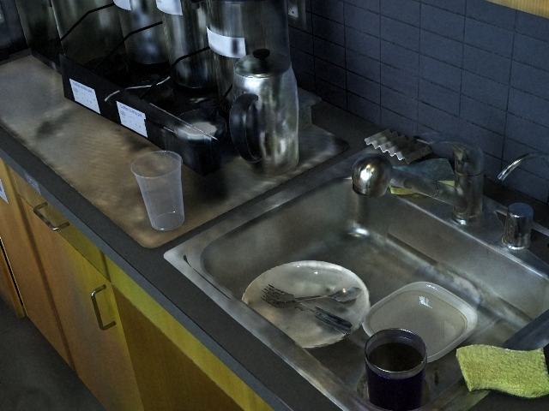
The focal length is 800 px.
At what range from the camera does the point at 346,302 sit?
1365mm

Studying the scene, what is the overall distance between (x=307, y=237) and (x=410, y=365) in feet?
1.382

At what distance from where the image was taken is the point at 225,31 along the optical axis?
4.772 feet

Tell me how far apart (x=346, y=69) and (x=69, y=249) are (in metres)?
0.684

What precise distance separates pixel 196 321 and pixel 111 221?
326mm

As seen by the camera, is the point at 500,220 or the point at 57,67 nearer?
the point at 500,220

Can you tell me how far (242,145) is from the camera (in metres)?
1.378

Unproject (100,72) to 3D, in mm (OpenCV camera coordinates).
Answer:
(-382, -293, 1754)

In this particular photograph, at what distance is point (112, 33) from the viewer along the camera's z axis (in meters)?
1.917

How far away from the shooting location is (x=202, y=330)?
117.6cm

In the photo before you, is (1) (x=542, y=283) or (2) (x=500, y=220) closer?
(1) (x=542, y=283)

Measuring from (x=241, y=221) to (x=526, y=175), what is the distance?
494 millimetres

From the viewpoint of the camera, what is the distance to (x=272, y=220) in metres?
1.411

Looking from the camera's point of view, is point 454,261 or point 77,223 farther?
point 77,223

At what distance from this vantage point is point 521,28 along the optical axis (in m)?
1.245

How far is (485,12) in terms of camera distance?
50.69 inches

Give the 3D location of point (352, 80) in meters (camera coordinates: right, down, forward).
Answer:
(0.160, -0.254, 1.627)
